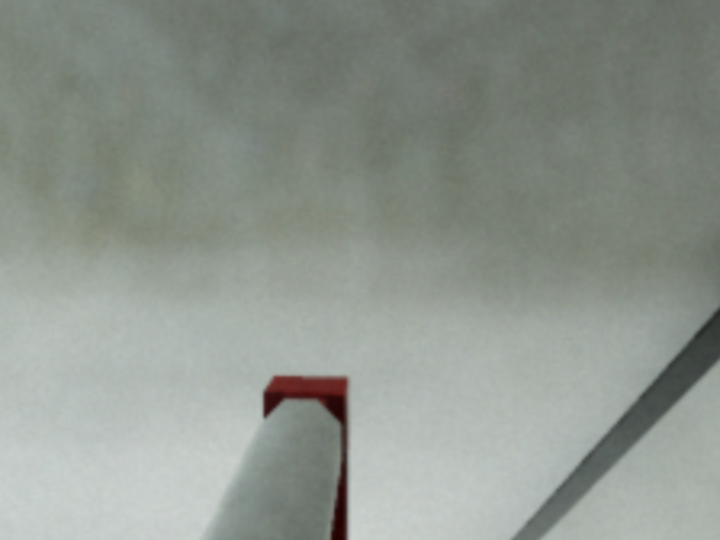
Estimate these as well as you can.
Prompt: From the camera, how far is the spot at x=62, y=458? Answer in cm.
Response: 175.0

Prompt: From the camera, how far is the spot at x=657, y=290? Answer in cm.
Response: 121.7

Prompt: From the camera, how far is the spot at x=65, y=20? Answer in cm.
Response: 73.6

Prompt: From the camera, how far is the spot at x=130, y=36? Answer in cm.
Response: 75.5

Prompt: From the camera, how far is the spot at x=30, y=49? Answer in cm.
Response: 76.8

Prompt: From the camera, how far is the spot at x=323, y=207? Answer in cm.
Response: 101.0

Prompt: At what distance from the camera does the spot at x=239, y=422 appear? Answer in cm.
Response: 161.6

